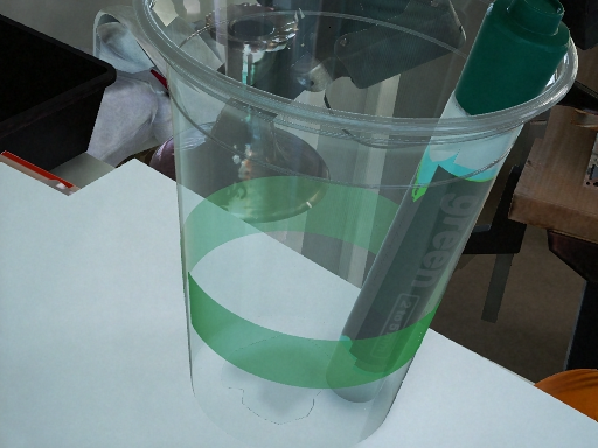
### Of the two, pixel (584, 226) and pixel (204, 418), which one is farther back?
Pixel (584, 226)

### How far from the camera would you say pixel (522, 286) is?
235.4 cm

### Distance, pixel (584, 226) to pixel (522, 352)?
112.8 cm

